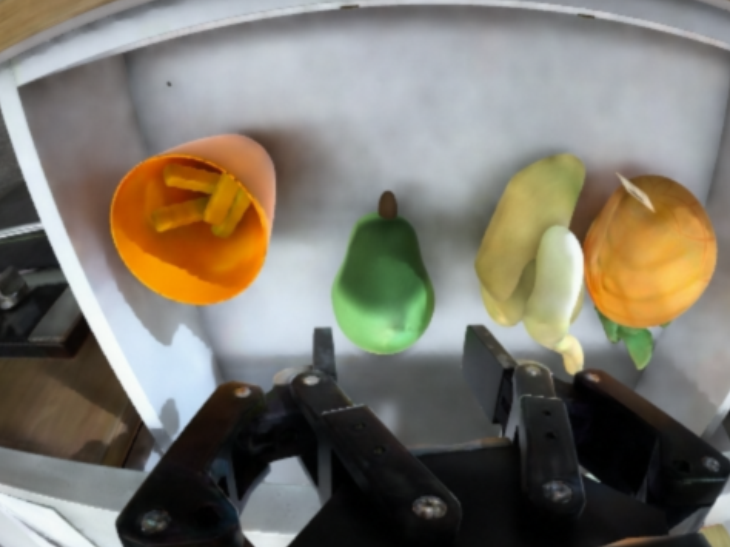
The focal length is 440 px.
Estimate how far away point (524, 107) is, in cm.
20.8
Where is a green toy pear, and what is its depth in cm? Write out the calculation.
Position in the image: (395, 302)
Opposite edges: (358, 220), (399, 351)
Apparent size = √((399 − 358)² + (351 − 220)²) = 137 px
True size ≈ 7.4 cm
Distance from the camera = focal length × true size / apparent size = 440 × 7.4 / 137 = 23.8 cm
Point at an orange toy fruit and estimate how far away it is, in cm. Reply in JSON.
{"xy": [669, 248], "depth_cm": 17.3}
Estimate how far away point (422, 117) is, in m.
0.220
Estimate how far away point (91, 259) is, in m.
0.194
